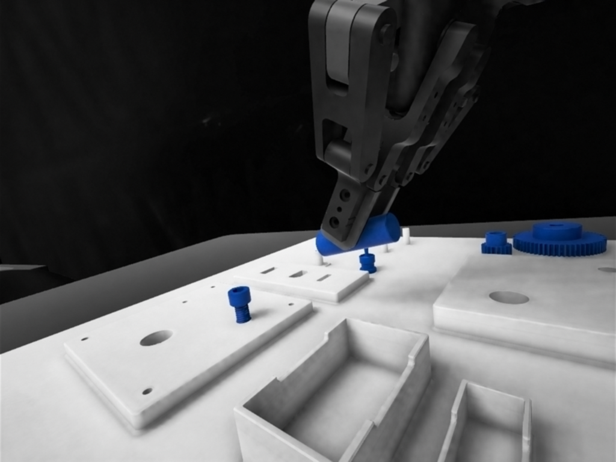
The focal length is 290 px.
(1) distance camera the blue stepped cylinder @ (369, 262)
(in inches) Tell me briefly.
Solution: The z-distance from the camera to the blue stepped cylinder @ (369, 262) is 9.8 inches.
(2) How far from the camera would you say the large blue gear @ (541, 237) is? (in inches) Tell me briefly.
Solution: From the viewpoint of this photo, the large blue gear @ (541, 237) is 9.9 inches away.
(3) Compute the depth of the small blue bolt @ (241, 305) in camera coordinates. (in inches) Tell me briefly.
Solution: From the lens, the small blue bolt @ (241, 305) is about 6.5 inches away.
(4) Point (370, 364) and point (587, 418): which of them is farther from the lens? Tell me briefly.
Solution: Of point (370, 364) and point (587, 418), the more remote from the camera is point (370, 364).
(5) From this vantage point, how far off is point (485, 56)? (in inches) Tell me briefly.
Solution: Point (485, 56) sits 4.8 inches from the camera.
